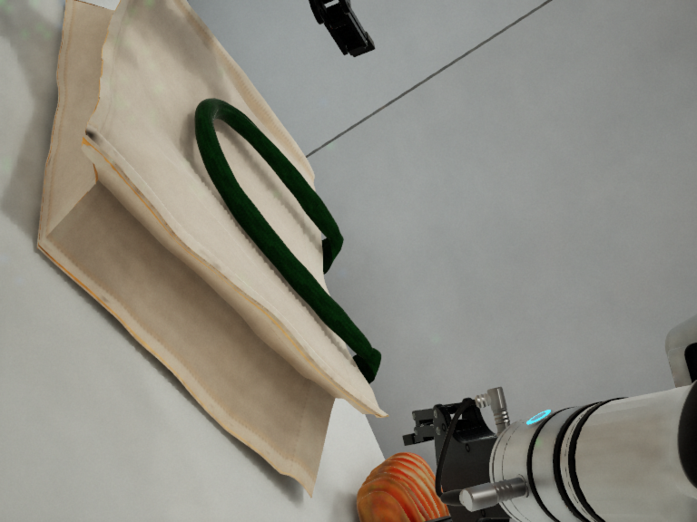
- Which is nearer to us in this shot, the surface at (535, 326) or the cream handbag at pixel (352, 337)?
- the cream handbag at pixel (352, 337)
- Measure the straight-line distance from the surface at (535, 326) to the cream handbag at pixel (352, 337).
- 25.5 centimeters
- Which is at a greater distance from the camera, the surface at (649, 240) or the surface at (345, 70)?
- the surface at (345, 70)
